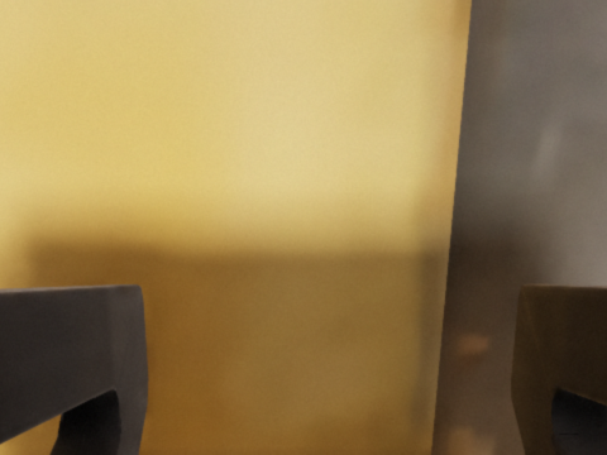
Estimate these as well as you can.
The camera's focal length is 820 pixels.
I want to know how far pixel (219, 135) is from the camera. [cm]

12.8 cm

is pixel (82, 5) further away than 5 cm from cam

yes

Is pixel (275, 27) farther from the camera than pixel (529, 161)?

no

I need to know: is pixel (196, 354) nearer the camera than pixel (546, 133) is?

yes

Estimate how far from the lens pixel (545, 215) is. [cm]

17.5 cm

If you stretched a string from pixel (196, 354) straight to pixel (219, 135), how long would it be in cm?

4.0 cm

